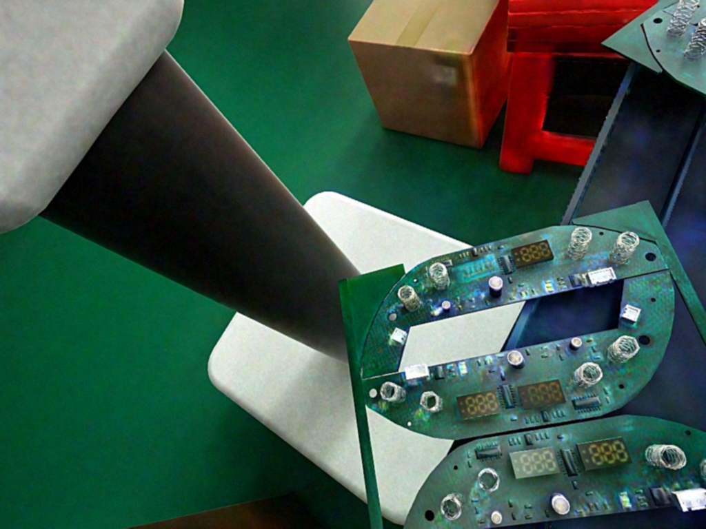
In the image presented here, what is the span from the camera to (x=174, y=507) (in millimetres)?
1069

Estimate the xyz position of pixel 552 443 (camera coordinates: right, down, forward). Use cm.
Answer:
(9.0, 8.1, 19.8)

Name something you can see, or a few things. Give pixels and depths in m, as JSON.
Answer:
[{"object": "red plastic stool", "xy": [578, 76], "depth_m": 0.792}, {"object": "fitted display", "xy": [607, 457], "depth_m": 0.187}, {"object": "red tray", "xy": [611, 16], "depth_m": 0.690}, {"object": "electronic component", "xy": [543, 253], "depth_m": 0.226}, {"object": "green circuit board panel", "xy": [404, 398], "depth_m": 0.223}]

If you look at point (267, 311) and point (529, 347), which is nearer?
point (529, 347)

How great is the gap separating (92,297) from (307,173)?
81.3 cm

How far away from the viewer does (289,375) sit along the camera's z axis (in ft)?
2.69

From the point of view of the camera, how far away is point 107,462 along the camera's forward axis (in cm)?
117.6

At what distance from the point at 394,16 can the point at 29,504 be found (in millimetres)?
1589

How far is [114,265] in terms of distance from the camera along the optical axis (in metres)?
1.44

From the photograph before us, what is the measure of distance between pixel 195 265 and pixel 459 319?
0.54 meters

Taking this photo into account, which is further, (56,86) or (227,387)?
(227,387)

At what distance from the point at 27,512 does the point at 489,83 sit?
5.431 ft

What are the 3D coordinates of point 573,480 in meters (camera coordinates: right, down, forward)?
(0.096, 0.094, 0.190)

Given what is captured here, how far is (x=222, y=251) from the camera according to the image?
0.32 metres

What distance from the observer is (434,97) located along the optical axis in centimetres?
104.9

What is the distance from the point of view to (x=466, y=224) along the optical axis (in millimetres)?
1093

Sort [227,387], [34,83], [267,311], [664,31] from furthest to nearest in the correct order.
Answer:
1. [227,387]
2. [267,311]
3. [664,31]
4. [34,83]

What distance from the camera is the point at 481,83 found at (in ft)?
3.22
